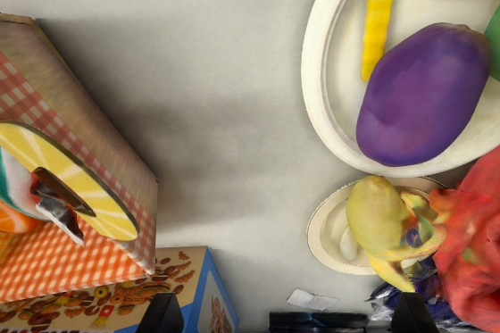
Hey, how wide's the purple rounded toy at pixel column 437, row 56? Report lengths in inches. Number only.
2.6
Find the depth of the small white flat packet at pixel column 297, row 294. Report lengths in inches. Number only.
15.9
Is the purple rounded toy at pixel column 437, row 56 farther from the camera than the yellow plush toy at pixel column 383, row 230, or is it the other way around?
yellow plush toy
